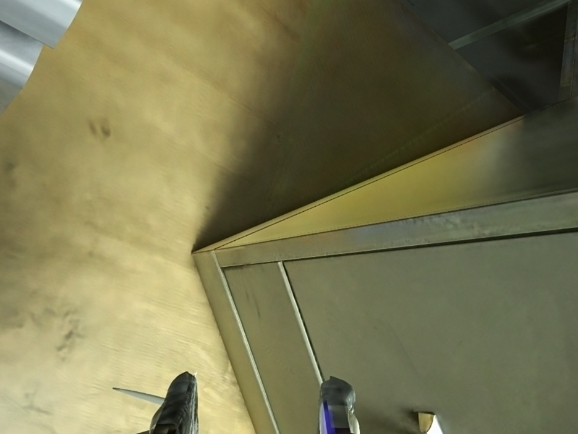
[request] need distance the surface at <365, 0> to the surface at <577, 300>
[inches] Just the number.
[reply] 21.0
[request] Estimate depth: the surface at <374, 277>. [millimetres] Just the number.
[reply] 336
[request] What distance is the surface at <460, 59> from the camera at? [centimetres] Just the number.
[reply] 79.3
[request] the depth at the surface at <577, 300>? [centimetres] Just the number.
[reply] 24.5
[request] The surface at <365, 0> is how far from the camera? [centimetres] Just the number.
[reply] 68.5
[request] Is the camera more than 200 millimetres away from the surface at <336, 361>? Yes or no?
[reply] Yes
